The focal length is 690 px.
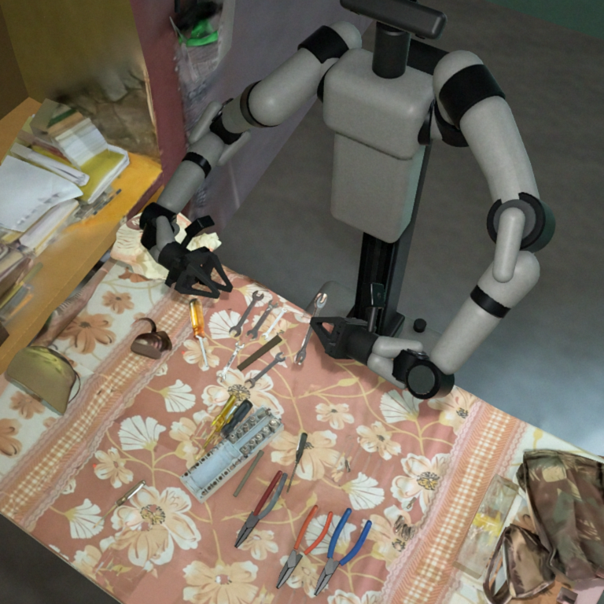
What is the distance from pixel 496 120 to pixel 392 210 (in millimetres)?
404

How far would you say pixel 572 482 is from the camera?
1.225 metres

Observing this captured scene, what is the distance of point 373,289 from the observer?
1.177 m

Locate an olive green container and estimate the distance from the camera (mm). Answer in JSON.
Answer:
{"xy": [34, 366], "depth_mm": 1316}

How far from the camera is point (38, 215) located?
1827 millimetres

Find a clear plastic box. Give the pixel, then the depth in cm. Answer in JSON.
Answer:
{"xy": [470, 551], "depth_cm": 117.4}

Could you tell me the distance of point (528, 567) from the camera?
1156 mm

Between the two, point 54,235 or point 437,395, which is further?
point 54,235

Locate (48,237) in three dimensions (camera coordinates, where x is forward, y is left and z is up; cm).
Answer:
(189.7, 69.5, 17.8)

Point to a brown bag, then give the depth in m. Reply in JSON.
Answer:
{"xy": [572, 531], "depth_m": 1.150}

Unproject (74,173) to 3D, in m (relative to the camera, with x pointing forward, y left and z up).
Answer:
(1.980, 0.651, 0.368)

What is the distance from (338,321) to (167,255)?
14.27 inches

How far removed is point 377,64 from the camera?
1194mm

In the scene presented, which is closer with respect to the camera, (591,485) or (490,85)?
(490,85)

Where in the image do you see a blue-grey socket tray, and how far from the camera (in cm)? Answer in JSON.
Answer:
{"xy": [215, 476], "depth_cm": 126.1}

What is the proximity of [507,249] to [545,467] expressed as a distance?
0.463 m

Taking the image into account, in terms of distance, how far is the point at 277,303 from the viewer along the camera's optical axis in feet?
4.872

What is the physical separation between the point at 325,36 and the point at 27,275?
1046 mm

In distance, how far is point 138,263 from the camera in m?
1.447

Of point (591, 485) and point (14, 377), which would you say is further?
point (14, 377)

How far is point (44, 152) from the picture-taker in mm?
2060
